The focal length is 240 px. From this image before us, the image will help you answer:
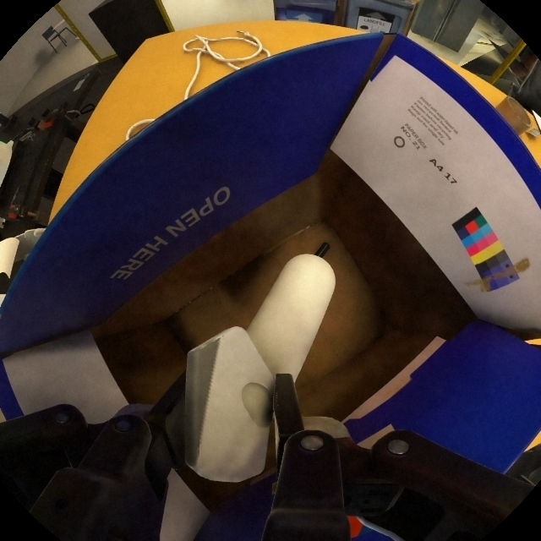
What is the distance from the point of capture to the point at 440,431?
2.67 inches

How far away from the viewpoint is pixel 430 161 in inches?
2.79

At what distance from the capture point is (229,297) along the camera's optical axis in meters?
0.271

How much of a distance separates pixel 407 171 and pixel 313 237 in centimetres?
18.9

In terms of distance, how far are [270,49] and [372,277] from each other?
1.501 ft

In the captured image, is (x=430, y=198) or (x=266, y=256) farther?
(x=266, y=256)

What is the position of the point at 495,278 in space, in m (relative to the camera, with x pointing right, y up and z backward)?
(0.103, -0.004, -0.073)

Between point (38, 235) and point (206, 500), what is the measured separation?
0.319m

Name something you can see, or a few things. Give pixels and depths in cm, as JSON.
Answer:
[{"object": "handheld controller", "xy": [225, 421], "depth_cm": 6.3}]

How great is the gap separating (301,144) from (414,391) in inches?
5.33

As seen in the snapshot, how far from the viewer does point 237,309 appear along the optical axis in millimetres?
269

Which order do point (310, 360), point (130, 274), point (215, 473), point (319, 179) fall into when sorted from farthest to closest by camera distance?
point (310, 360), point (319, 179), point (130, 274), point (215, 473)

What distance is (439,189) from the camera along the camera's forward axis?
0.245 ft

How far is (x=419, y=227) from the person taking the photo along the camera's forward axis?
9.1 centimetres

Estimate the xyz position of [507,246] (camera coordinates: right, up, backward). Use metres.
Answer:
(0.098, 0.010, -0.062)

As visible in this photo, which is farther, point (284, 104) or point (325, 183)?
point (325, 183)

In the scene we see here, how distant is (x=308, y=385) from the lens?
0.823 ft

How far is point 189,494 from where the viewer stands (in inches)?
3.84
